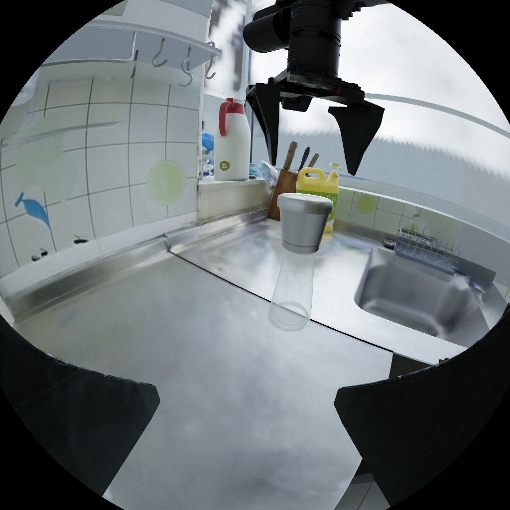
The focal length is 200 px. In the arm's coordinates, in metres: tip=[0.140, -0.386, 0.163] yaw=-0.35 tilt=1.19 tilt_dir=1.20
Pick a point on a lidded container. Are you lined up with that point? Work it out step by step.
Lidded container: pixel (294, 201)
Spot straight below the gripper: (245, 441)
Offset right in the image ≈ 0.043 m
Offset up in the image ≈ 0.157 m
Image right, in the arm's axes = (cos(yaw), sin(yaw)) = (cos(-0.35), sin(-0.35)) = (0.939, -0.343)
Image up, in the arm's axes = (-sin(yaw), cos(yaw)) = (0.343, 0.939)
Move = offset right × image right + offset up × image up = 0.043 × (0.939, -0.343) + 0.157 × (0.343, 0.939) = (0.094, 0.133) m
Target = tip + move = (0.140, -0.386) + (0.094, 0.133) = (0.234, -0.253) m
Length of the move = √(0.094² + 0.133²) = 0.163 m
Lined up (within 0.02 m)? 0.163 ≥ 0.02, so no
